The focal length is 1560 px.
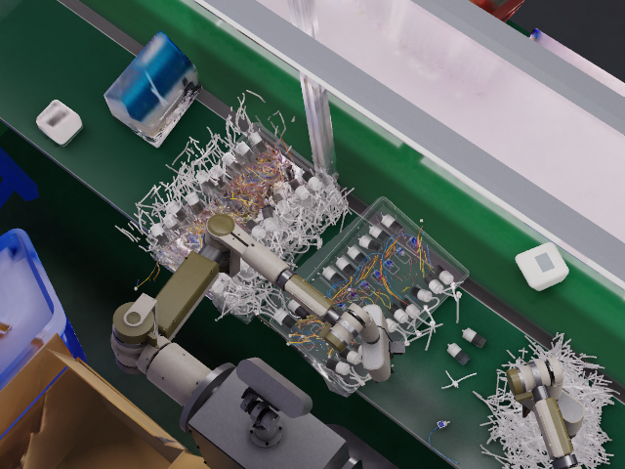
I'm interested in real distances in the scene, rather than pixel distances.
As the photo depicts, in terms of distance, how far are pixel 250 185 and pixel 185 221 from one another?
0.183 m

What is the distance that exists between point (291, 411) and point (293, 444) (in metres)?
0.156

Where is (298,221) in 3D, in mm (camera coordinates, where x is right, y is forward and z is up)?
(-34, 3705, 31)

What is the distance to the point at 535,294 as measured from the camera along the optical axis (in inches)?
146.73

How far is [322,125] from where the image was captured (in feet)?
11.853

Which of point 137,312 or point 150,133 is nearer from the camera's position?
point 137,312

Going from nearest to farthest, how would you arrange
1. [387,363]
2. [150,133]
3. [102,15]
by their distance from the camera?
[387,363], [150,133], [102,15]

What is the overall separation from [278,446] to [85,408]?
1187 mm

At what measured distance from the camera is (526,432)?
3.549 m

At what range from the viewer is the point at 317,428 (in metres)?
3.005

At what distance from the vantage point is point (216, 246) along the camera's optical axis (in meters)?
3.409

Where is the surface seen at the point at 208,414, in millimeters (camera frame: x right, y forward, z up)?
(-203, 3036, -352)

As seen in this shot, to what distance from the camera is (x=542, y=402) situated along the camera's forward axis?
2.927 m

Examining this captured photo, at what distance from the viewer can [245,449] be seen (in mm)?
2999

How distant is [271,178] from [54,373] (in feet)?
2.369

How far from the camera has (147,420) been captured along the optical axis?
373.3 cm

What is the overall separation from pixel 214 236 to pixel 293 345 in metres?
0.450

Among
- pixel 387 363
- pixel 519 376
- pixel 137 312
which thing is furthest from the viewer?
pixel 387 363

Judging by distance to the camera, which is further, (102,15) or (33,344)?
(102,15)

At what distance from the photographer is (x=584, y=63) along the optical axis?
12.982 feet

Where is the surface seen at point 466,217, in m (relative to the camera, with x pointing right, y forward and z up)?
(0.379, 3.832, 0.042)

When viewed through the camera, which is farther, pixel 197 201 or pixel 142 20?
pixel 142 20

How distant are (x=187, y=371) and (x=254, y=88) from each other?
44.47 inches
